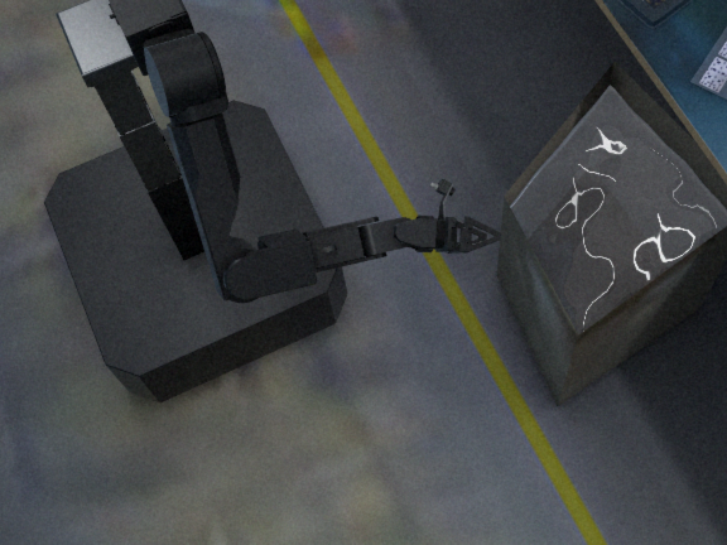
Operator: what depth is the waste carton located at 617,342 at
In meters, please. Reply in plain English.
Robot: Its depth is about 2.54 meters.
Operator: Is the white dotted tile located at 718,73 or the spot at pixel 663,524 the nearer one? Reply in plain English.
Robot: It's the white dotted tile located at 718,73.
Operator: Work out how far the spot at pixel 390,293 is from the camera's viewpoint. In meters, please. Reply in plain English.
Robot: I'd say 2.87 meters.
